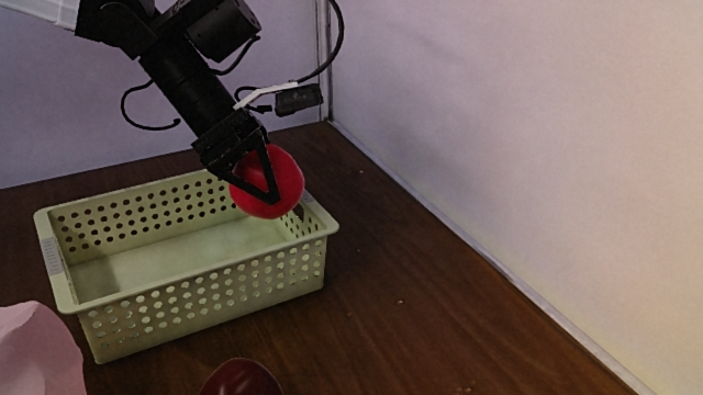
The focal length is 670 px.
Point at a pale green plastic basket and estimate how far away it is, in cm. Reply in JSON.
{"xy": [215, 256], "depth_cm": 83.7}
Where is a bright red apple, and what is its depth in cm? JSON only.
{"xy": [282, 167], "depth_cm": 71.2}
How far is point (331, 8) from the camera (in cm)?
113.9
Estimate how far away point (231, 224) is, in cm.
90.0
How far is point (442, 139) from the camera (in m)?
0.92
